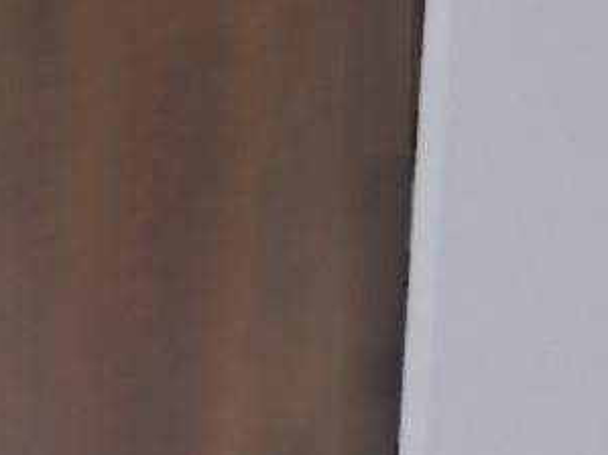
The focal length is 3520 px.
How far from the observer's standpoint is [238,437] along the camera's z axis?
1.438ft

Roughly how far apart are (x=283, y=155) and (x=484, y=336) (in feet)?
0.223

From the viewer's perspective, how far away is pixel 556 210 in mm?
395

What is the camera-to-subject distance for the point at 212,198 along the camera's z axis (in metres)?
0.449

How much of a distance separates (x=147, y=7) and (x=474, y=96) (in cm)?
7.2

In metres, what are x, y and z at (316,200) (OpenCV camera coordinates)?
(0.002, -0.003, 0.449)

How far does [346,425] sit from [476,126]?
55 mm

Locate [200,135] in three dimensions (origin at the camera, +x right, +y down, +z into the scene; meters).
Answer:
(-0.013, -0.012, 0.452)

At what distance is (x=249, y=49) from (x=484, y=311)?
7.7cm

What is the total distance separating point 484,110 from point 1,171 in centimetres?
7.9

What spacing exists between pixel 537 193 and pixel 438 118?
0.014 metres

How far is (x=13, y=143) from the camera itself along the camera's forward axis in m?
0.453

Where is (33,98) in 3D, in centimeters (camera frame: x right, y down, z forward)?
(-3.5, -1.7, 45.5)

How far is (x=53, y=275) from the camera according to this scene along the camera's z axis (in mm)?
447

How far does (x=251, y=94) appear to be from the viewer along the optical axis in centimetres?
45.4

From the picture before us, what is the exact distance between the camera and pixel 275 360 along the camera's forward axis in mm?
442

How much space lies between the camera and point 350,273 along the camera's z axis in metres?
0.445

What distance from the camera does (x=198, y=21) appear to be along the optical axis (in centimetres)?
45.8
